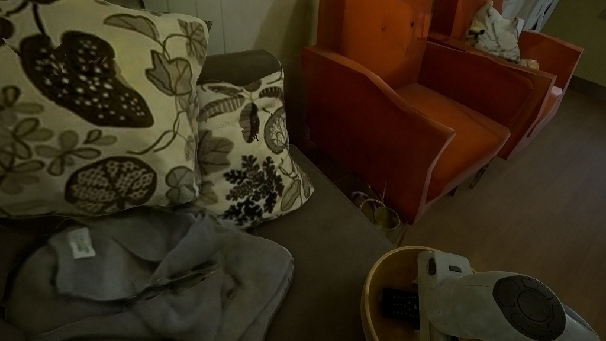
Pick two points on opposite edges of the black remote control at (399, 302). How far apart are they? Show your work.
True span: about 5.8 cm
Opposite edges: (397, 319), (401, 290)
Apparent span = sqrt((401 - 397)^2 + (319 - 290)^2) = 29 px
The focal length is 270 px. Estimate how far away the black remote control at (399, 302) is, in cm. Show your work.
Depth = focal length * true span / apparent span = 270 * 5.8 / 29 = 54.0 cm
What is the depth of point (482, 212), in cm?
144.2
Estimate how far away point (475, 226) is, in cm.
136.8
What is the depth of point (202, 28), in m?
0.543
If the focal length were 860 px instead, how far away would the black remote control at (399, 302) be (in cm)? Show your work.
Depth = focal length * true span / apparent span = 860 * 5.8 / 29 = 172.0 cm
